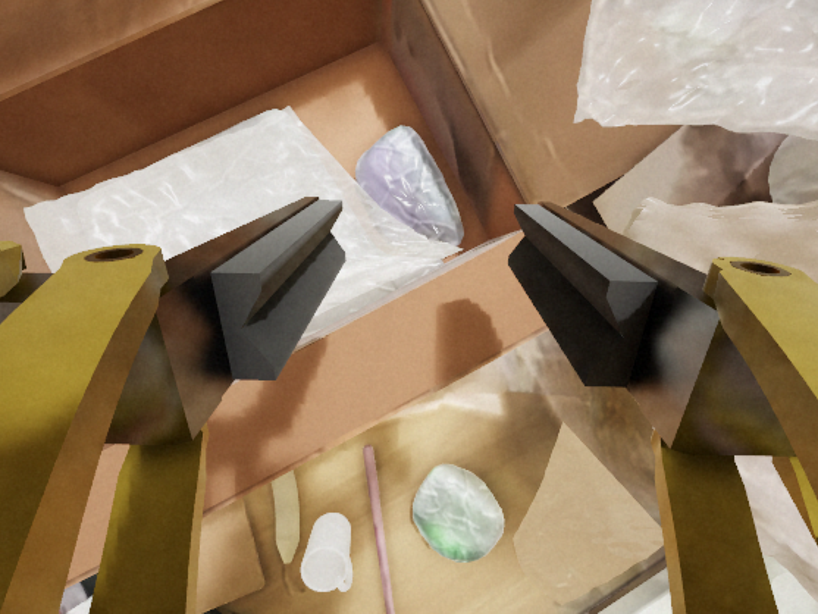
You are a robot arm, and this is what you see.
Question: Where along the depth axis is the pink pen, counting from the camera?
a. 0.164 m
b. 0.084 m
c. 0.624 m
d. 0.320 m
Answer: d

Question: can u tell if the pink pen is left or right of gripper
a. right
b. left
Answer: b

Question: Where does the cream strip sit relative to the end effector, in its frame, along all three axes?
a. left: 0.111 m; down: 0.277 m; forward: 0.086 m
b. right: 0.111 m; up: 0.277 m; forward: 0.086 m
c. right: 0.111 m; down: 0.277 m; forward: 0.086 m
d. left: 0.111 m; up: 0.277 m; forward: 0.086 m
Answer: a

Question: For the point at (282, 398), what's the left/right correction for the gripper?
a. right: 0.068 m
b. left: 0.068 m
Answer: b

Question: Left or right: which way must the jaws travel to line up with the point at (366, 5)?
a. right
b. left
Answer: b

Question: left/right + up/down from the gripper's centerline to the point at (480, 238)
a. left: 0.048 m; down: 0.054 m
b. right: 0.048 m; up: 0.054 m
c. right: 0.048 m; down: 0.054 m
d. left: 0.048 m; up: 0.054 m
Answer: c

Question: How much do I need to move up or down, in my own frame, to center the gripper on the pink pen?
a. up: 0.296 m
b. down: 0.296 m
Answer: b

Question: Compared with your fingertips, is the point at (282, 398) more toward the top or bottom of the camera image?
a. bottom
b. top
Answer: a

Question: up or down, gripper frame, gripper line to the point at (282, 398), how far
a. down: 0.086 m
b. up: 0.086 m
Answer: a

